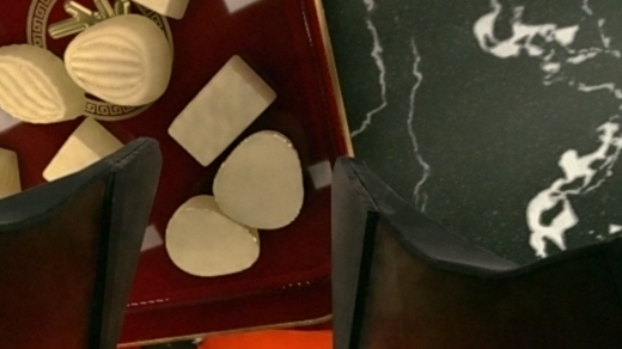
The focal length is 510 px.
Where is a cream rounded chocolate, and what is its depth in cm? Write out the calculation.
Pixel: (225, 248)
Opposite edges: (174, 215), (246, 268)
Apparent size = sqrt((246 - 174)^2 + (268 - 215)^2) = 89 px
Physical size ≈ 3.5 cm
Distance from the camera = focal length * physical size / apparent size = 510 * 3.5 / 89 = 20.1 cm
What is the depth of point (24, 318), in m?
0.081
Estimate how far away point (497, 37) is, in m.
0.168
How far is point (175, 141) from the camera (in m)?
0.196
